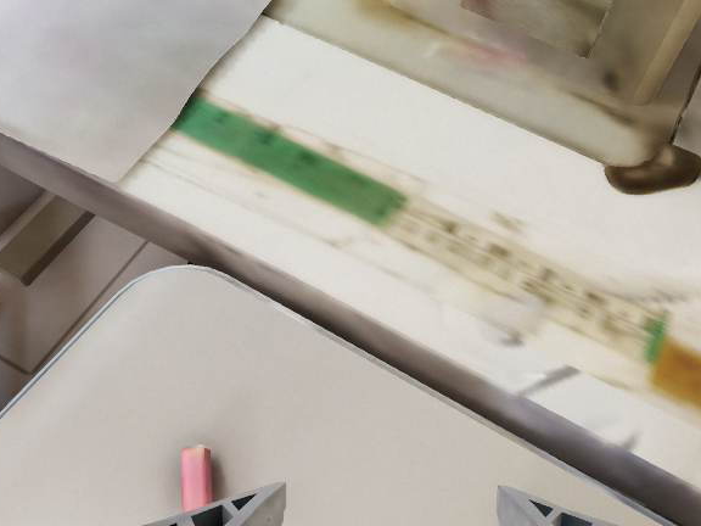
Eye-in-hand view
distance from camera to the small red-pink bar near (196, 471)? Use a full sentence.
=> The small red-pink bar near (196, 471) has a depth from the camera of 21.1 cm.
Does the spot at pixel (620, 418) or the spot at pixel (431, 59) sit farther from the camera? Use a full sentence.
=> Between the spot at pixel (620, 418) and the spot at pixel (431, 59), the greater distance from the camera belongs to the spot at pixel (431, 59).
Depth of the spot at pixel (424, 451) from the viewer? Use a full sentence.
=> Seen from the camera, the spot at pixel (424, 451) lies at a depth of 22.8 cm.
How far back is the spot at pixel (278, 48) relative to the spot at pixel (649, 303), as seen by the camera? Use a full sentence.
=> Measured from the camera, the spot at pixel (278, 48) sits behind the spot at pixel (649, 303) by 6.0 cm.
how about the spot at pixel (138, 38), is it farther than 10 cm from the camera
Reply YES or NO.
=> YES
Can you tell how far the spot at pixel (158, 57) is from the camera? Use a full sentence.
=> The distance between the lens and the spot at pixel (158, 57) is 28.9 cm.
